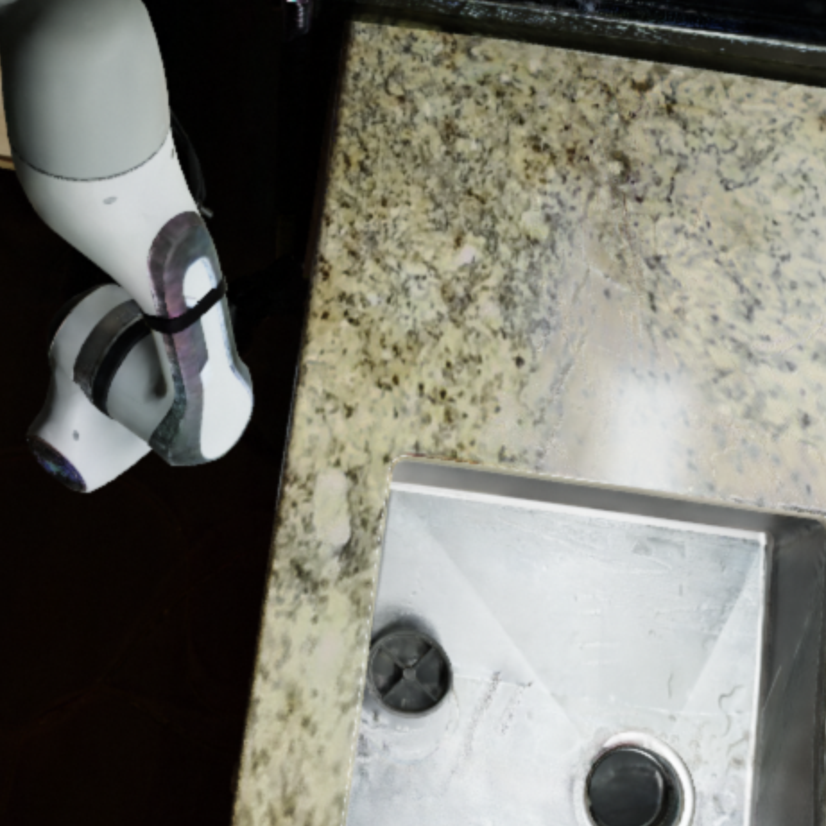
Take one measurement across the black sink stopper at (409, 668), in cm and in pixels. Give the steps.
Actual size ≈ 7.9 cm
Edges: (409, 628), (409, 718)
Size in pixels = 718 - 628 = 90 px
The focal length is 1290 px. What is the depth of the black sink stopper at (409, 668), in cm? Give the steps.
Depth = focal length · actual size / size in pixels = 1290 · 7.9 / 90 = 113.2 cm
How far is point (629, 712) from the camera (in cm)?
120.7
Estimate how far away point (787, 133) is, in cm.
116.9
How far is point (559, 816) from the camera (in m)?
1.185
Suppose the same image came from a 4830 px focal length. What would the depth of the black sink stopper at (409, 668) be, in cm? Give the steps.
Depth = focal length · actual size / size in pixels = 4830 · 7.9 / 90 = 424.0 cm
